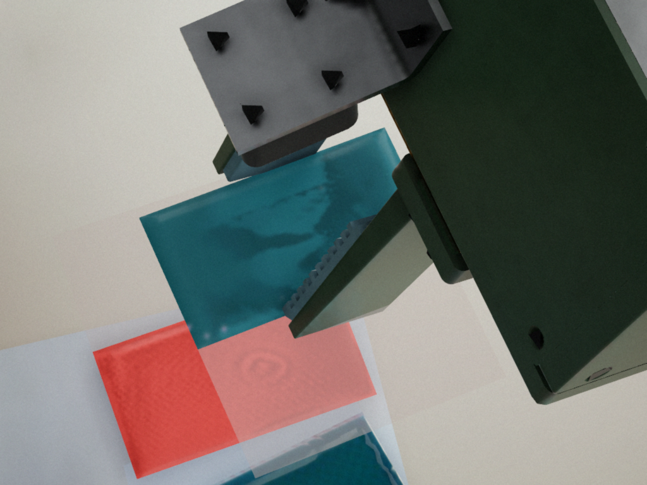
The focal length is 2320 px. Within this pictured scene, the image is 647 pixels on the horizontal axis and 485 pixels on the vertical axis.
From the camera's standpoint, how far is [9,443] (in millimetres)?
567

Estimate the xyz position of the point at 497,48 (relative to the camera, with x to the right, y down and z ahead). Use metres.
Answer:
(0.030, -0.034, 0.403)

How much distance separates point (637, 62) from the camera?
0.373 m

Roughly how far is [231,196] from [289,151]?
0.297ft

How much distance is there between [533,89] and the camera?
39.6 centimetres

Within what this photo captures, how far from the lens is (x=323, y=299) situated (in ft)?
1.645

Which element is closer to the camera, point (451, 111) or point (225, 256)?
point (451, 111)

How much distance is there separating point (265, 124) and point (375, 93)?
0.021m

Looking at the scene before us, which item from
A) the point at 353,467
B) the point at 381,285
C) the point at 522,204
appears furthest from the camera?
the point at 353,467

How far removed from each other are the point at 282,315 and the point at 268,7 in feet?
0.355

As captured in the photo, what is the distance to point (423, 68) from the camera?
1.395ft

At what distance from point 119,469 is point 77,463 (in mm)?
10

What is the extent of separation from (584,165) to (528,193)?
1.9cm

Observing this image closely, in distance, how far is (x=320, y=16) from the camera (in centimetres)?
43.1

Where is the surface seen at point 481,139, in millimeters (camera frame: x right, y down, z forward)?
(28, -18, 414)

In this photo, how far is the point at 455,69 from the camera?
1.364 feet

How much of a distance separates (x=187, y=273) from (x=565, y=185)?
0.145 meters

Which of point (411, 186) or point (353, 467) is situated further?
point (353, 467)

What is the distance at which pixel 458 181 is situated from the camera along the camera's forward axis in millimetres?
425

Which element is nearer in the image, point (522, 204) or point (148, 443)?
point (522, 204)

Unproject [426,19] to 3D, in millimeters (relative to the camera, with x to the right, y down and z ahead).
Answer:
(18, -40, 416)

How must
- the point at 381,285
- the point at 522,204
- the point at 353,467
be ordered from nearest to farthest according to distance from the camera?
the point at 522,204
the point at 381,285
the point at 353,467

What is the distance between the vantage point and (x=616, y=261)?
0.388 m
